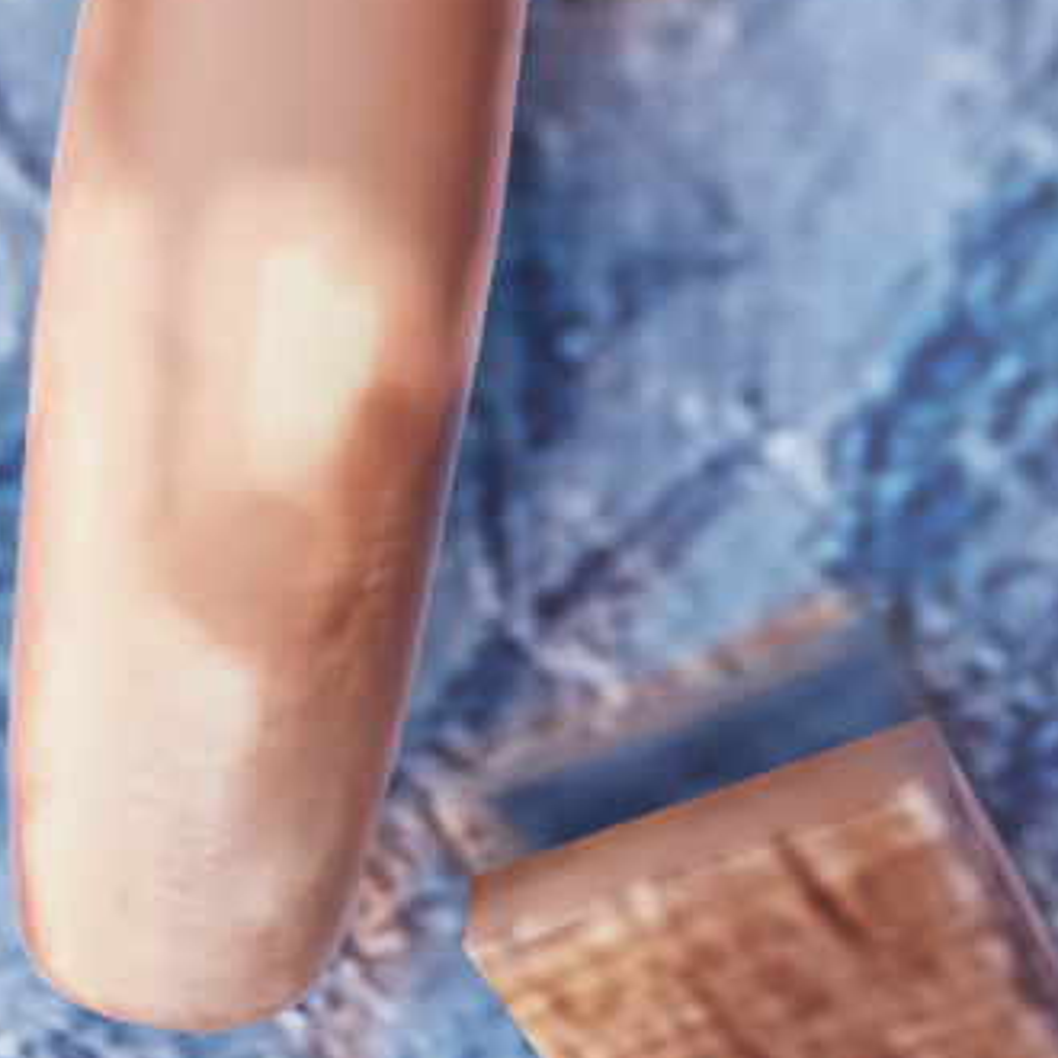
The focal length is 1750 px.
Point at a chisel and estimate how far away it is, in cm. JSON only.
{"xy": [190, 389], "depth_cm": 12.0}
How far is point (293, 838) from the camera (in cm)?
14.2
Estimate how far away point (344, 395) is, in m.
0.122
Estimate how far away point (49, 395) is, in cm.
12.6
